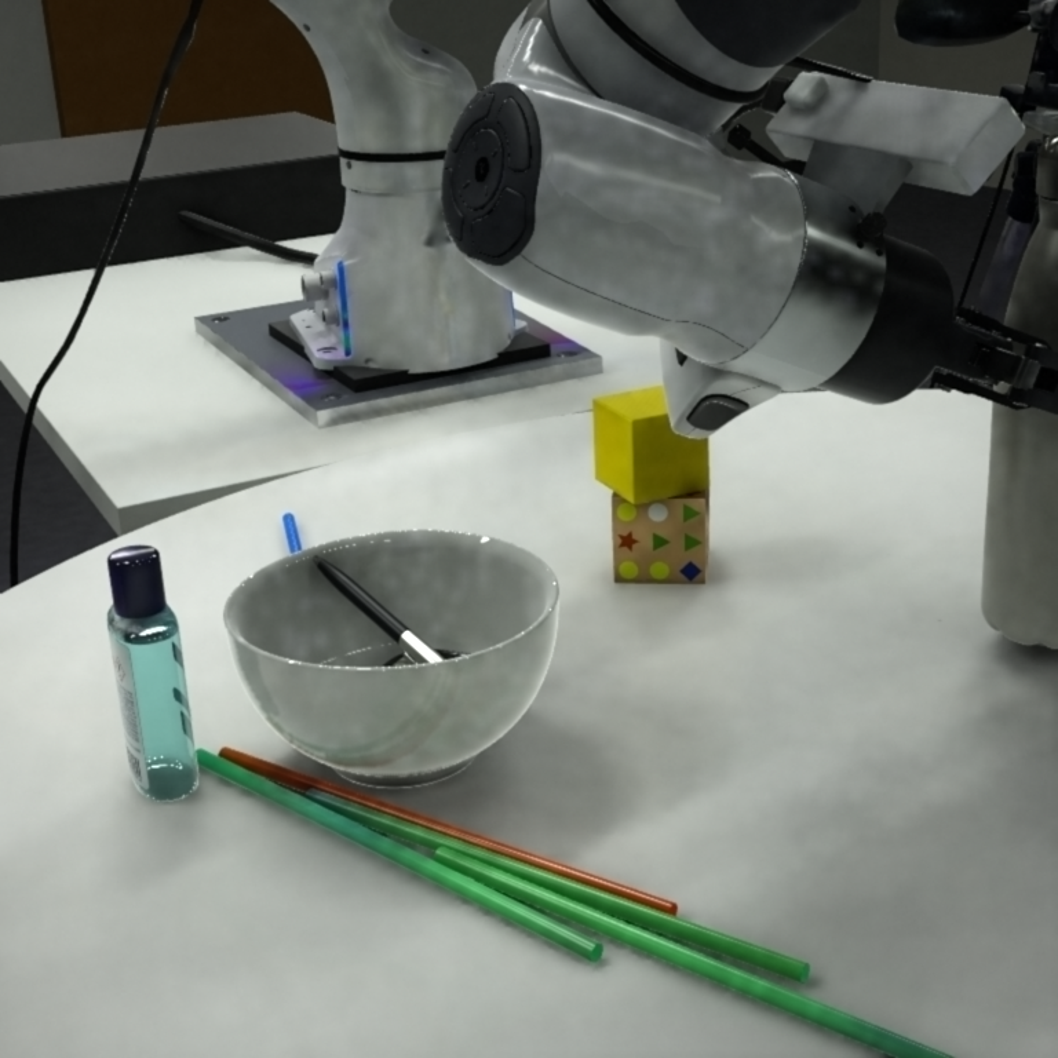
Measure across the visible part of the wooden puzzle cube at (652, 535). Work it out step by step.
Physical span ~ 5.6 cm
Opposite edges: (611, 535), (709, 535)
Span in the image = 709 - 611 = 98 px
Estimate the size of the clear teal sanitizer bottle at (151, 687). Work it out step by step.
Physical span ~ 8.8 cm
Opposite edges: (142, 618), (168, 801)
Span in the image = sqrt((168 - 142)**2 + (801 - 618)**2) = 185 px
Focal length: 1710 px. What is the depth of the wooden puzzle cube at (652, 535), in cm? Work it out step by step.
Depth = focal length * physical span / span in the image = 1710 * 5.6 / 98 = 97.7 cm
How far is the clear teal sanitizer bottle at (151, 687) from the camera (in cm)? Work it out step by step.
Depth = focal length * physical span / span in the image = 1710 * 8.8 / 185 = 81.3 cm
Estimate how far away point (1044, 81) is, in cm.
144.7
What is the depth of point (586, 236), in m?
0.654
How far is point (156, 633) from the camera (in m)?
0.753
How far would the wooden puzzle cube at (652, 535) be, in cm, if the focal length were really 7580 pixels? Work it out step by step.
Depth = focal length * physical span / span in the image = 7580 * 5.6 / 98 = 433.1 cm
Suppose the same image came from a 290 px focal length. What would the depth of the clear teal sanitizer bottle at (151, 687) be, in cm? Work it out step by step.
Depth = focal length * physical span / span in the image = 290 * 8.8 / 185 = 13.8 cm
